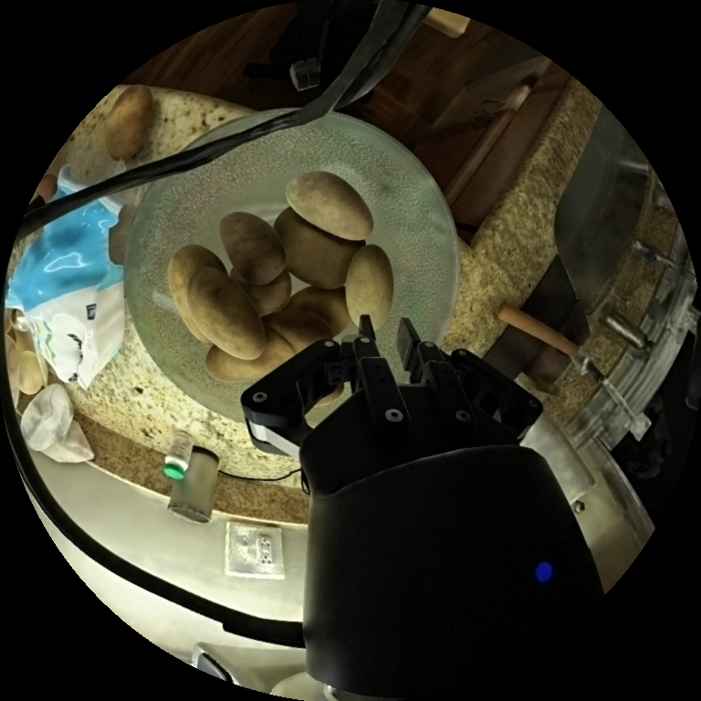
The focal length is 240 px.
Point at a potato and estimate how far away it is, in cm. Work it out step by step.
Position in the image: (365, 277)
Opposite edges: (346, 287), (393, 287)
Apparent span = 393 - 346 = 47 px
Real span ≈ 4.4 cm
Distance = focal length · real span / apparent span = 240 · 4.4 / 47 = 22.5 cm
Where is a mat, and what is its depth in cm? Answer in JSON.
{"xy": [556, 283], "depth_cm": 32.4}
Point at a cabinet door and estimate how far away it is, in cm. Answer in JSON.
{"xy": [446, 165], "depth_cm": 49.3}
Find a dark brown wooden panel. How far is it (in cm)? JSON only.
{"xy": [457, 110], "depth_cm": 54.6}
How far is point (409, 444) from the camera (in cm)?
7.3
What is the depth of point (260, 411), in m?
0.08
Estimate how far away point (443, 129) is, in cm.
58.6
